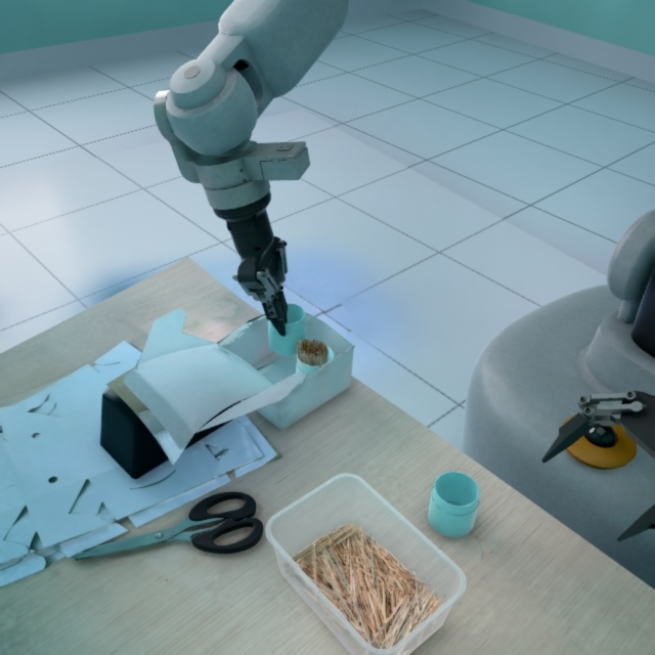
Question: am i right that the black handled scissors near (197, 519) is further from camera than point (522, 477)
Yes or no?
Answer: No

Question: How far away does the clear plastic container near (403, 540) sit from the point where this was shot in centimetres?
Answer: The clear plastic container near (403, 540) is at a depth of 70.4 cm.

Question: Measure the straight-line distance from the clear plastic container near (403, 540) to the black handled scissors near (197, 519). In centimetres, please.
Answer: From the clear plastic container near (403, 540) to the black handled scissors near (197, 519) it is 22.9 cm.

